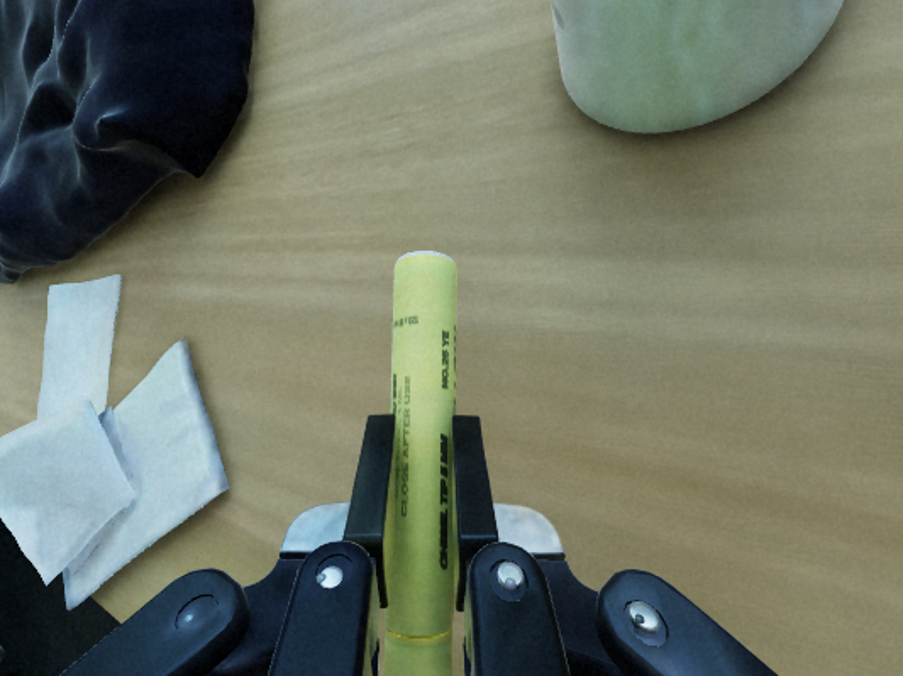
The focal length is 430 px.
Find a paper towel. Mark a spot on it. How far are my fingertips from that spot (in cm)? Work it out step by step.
Where the fingertips would meet: at (423, 444), depth ≈ 11.3 cm
Paper towel: at (85, 480), depth ≈ 31.1 cm
Forward = object depth − fingertip depth = 31.1 − 11.3 = 19.8 cm
Right of the fingertips ≈ -24.8 cm
Down from the fingertips ≈ 7.6 cm
Total distance = √(forward² + right² + down²) = √(19.8² + (-24.8)² + 7.6²) = 32.6 cm
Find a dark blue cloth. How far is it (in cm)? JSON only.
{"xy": [34, 199], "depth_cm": 37.8}
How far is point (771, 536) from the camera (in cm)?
13.7
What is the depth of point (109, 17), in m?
0.289
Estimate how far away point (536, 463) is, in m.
0.177
